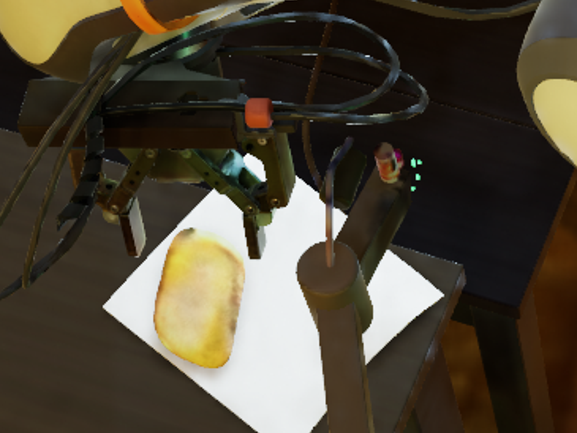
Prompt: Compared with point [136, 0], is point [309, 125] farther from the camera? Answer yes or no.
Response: yes

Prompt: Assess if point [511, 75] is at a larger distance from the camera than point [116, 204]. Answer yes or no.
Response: yes

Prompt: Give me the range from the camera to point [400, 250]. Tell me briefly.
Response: I'd estimate 127 centimeters.

